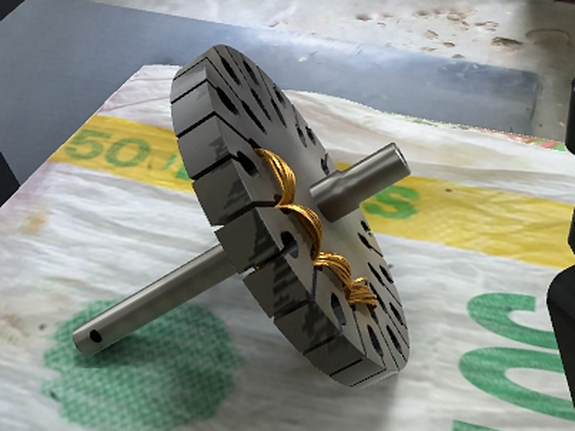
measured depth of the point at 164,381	22.9 cm
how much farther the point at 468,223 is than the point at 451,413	6.1 cm
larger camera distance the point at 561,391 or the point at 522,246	the point at 522,246
